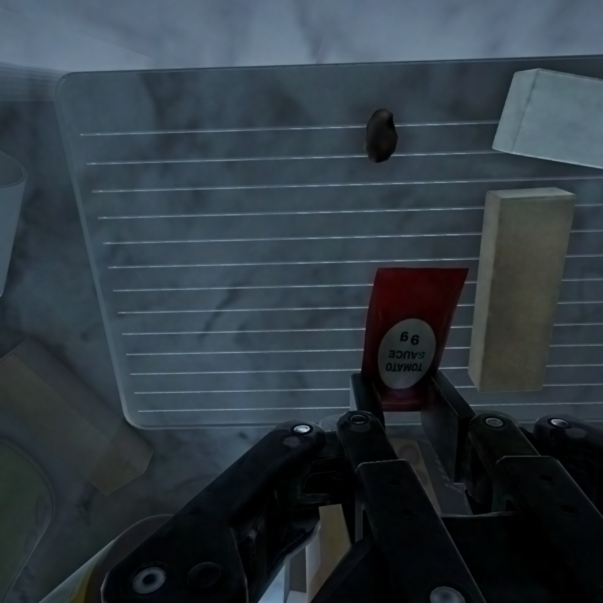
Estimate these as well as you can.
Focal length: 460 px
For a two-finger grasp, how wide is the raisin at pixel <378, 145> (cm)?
1.1 centimeters
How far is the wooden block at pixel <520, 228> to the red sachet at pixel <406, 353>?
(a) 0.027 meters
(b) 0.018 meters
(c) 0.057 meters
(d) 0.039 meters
(c) 0.057 meters
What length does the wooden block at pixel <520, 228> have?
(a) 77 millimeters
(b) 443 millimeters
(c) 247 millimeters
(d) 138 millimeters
(a) 77 millimeters
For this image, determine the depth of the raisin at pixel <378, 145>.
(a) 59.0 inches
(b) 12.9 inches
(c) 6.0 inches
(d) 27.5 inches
(c) 6.0 inches
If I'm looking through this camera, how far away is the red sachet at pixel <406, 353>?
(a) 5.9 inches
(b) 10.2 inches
(a) 5.9 inches
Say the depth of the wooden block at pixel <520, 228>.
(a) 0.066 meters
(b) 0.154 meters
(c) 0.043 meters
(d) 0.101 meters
(b) 0.154 meters
